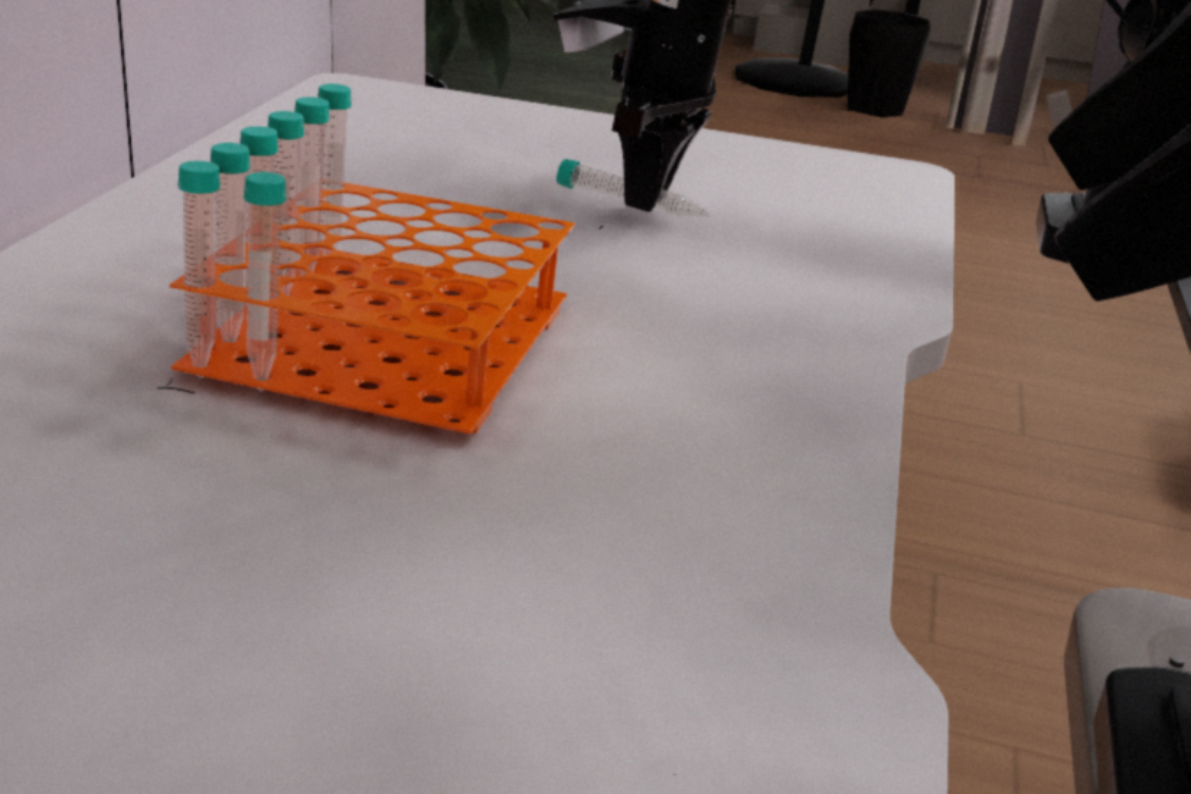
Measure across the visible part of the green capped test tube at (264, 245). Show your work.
Physical span ≈ 5.1 cm
Endpoints: (264, 206), (264, 301)
Span in pixels = 301 - 206 = 95 px
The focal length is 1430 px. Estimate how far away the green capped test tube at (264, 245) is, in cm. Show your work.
Distance from the camera = focal length * physical span / span in pixels = 1430 * 5.1 / 95 = 76.8 cm
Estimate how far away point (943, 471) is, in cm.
235.0
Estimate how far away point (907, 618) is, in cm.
196.3
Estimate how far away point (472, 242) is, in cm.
83.7
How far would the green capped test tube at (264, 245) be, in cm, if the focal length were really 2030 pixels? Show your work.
Distance from the camera = focal length * physical span / span in pixels = 2030 * 5.1 / 95 = 109.0 cm
